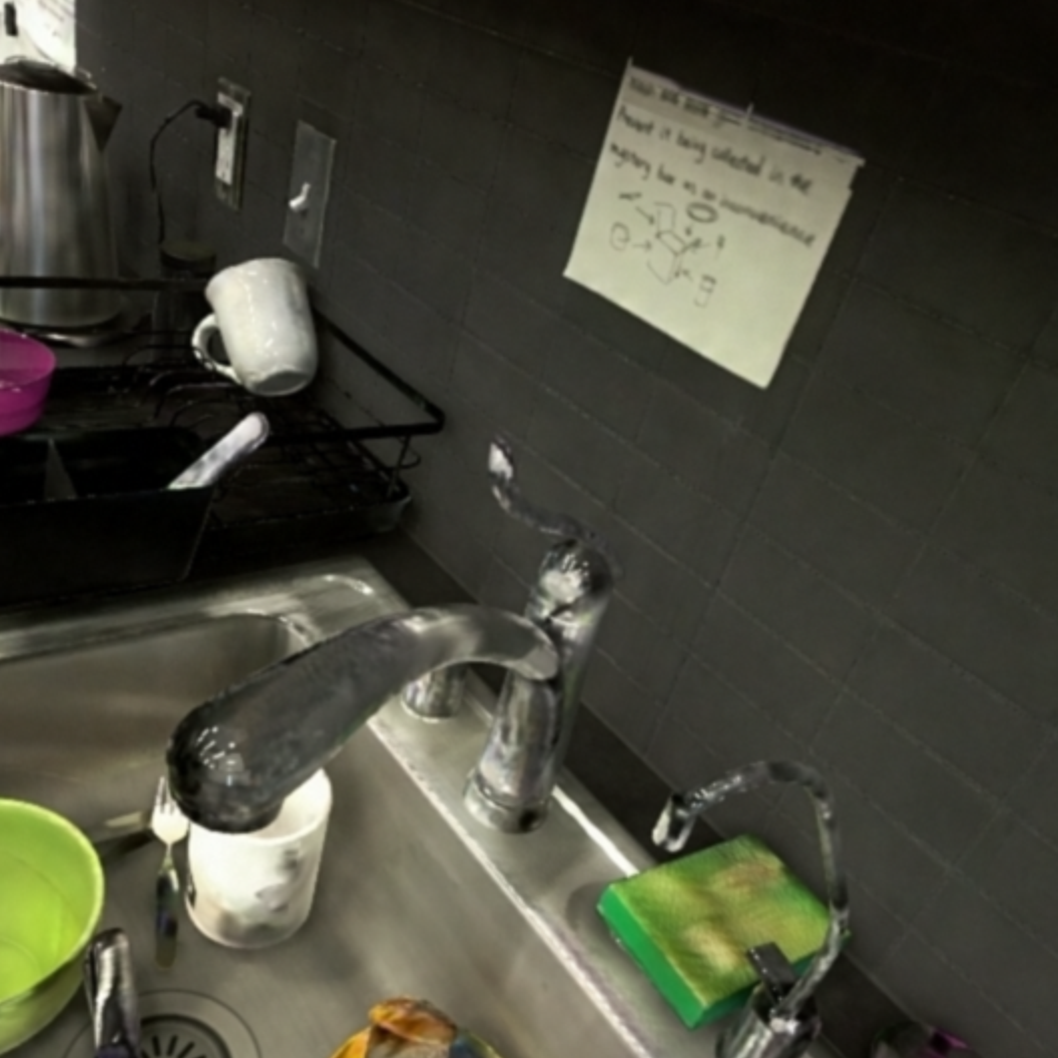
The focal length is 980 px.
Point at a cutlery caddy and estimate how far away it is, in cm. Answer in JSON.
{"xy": [99, 503], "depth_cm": 56.0}
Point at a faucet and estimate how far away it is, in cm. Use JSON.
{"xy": [556, 638], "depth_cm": 52.4}
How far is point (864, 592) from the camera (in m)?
0.525
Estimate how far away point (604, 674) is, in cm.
69.9
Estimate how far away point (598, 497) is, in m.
0.670
